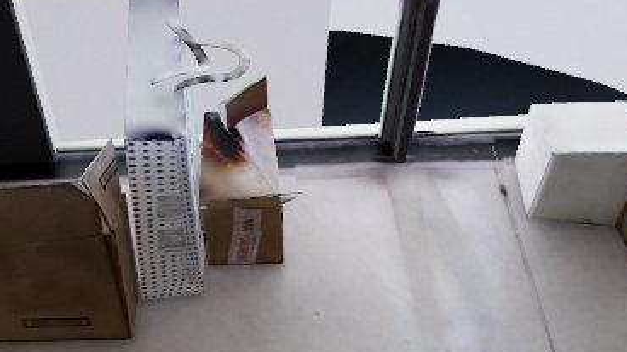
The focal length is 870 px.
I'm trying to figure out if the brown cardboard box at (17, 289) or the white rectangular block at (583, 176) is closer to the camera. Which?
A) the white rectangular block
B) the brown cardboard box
B
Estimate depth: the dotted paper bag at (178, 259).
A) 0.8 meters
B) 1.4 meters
B
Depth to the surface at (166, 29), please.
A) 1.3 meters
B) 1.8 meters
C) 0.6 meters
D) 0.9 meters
A
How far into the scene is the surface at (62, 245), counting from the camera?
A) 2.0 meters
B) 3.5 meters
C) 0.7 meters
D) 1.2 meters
D
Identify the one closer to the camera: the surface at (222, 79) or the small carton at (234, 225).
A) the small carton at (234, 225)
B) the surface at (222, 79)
B
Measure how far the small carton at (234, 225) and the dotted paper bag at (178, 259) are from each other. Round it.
0.1 meters
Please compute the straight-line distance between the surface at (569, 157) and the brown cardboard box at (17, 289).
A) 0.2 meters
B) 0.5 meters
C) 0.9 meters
C
